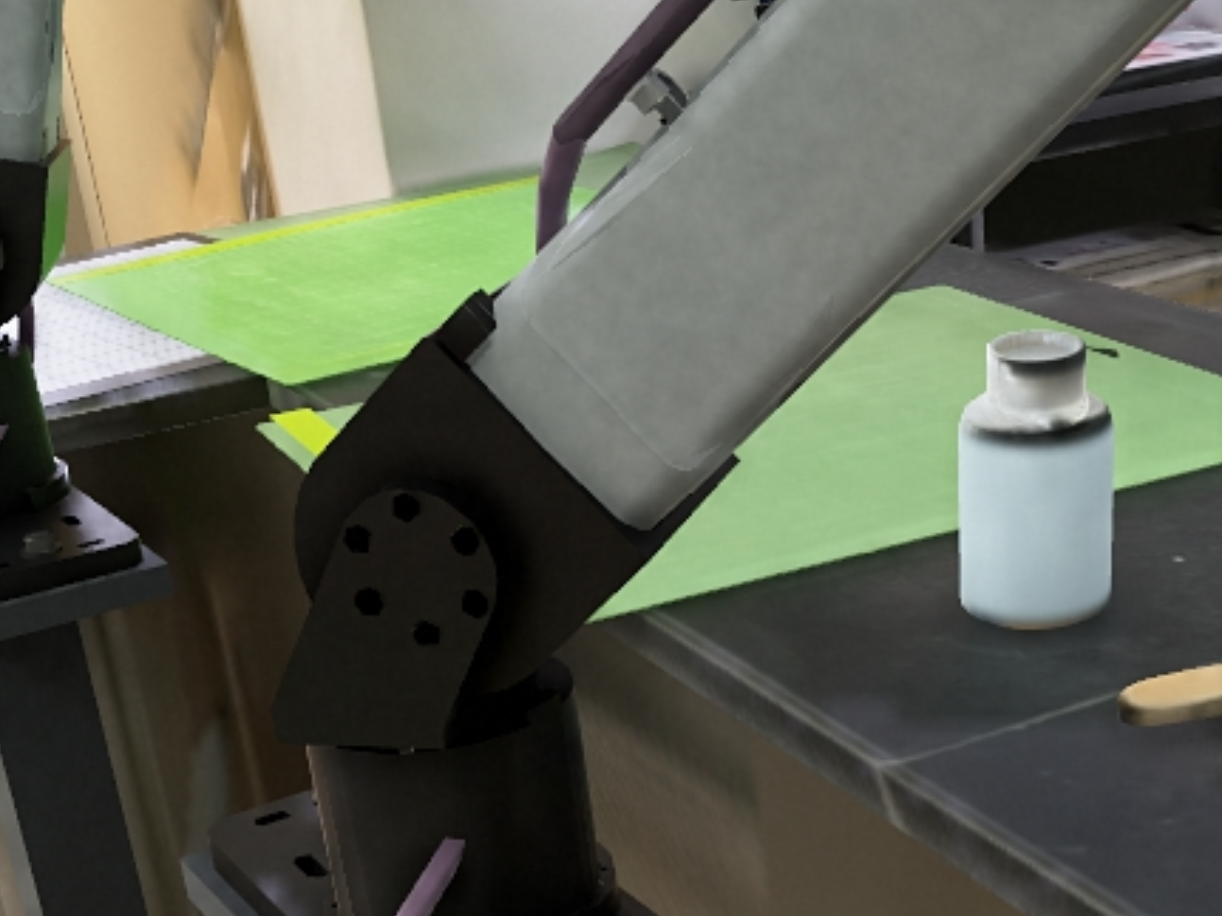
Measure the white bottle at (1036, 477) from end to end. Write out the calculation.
Real size ≈ 9.5 cm
Opposite edges: (1036, 329), (1036, 629)
Size in pixels = 629 − 329 = 300 px
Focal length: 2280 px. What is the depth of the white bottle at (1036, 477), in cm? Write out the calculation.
Depth = focal length × real size ÷ size in pixels = 2280 × 9.5 ÷ 300 = 72.2 cm
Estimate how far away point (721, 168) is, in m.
0.43
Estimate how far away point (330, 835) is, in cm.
51.7
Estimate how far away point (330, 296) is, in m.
1.27
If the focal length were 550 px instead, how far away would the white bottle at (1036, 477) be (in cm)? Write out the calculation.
Depth = focal length × real size ÷ size in pixels = 550 × 9.5 ÷ 300 = 17.4 cm
